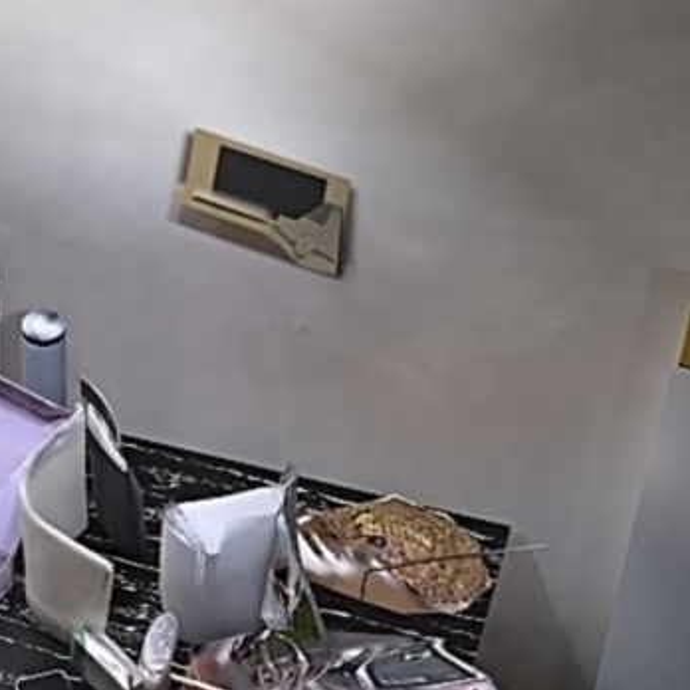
So how far away from us is point (78, 413) in this picture?
Roughly 3.51m.
How far does the camera sit from the small carton at pixel (112, 669)?
Roughly 3.41m.
Say the depth of the white curved panel at pixel (48, 482).
Roughly 3.52m.
